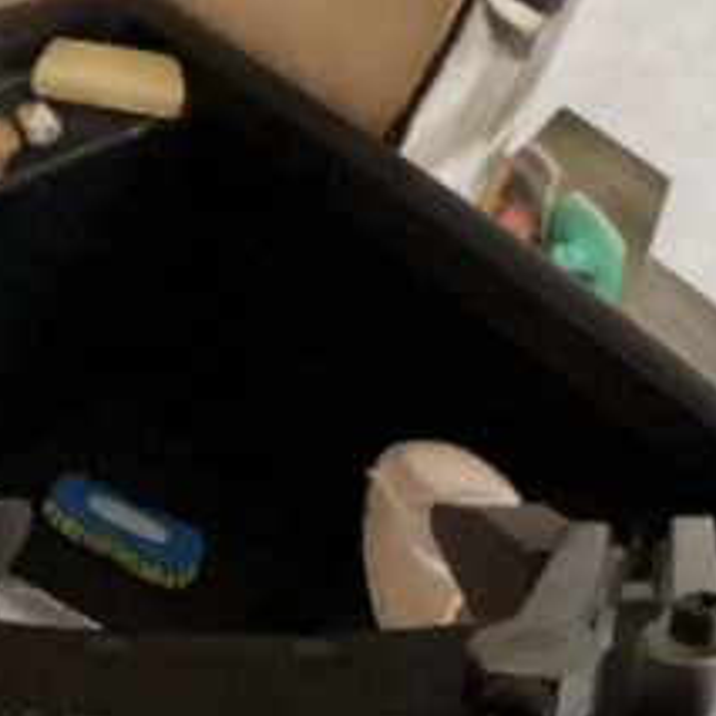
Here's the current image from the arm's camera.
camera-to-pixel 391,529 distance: 35 centimetres
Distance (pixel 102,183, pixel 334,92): 15 centimetres
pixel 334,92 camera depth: 41 centimetres
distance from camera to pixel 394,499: 36 centimetres
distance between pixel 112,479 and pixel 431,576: 31 centimetres
